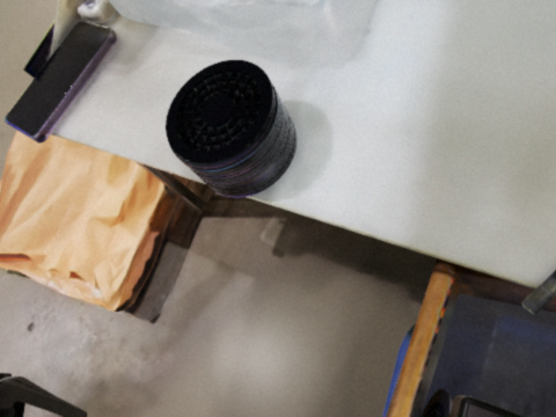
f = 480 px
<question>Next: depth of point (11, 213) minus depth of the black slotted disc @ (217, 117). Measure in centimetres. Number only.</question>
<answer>62.4</answer>
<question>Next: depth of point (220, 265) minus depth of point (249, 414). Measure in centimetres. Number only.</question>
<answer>12.4</answer>
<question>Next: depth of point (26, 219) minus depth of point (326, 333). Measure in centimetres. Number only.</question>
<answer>26.3</answer>
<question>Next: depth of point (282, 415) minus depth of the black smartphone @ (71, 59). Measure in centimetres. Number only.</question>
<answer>15.4</answer>
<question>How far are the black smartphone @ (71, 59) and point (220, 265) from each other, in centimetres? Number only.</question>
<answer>43.9</answer>
